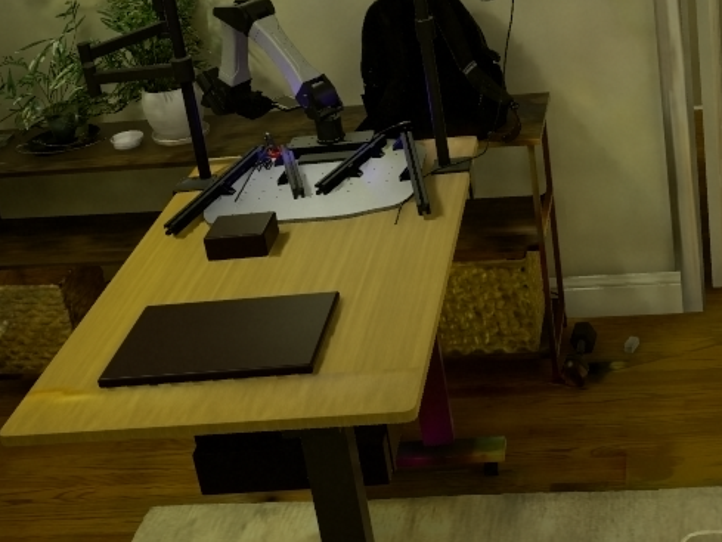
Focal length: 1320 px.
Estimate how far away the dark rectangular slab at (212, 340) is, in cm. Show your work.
Actual size ≈ 37.4 cm
Edges: (118, 348), (327, 332)
Size in the image = √((327 - 118)² + (348 - 332)²) = 210 px
Distance from the camera = focal length · actual size / size in the image = 1320 · 37.4 / 210 = 235.1 cm
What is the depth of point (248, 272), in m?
2.582
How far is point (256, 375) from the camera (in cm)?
218.4
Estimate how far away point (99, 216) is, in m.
4.114
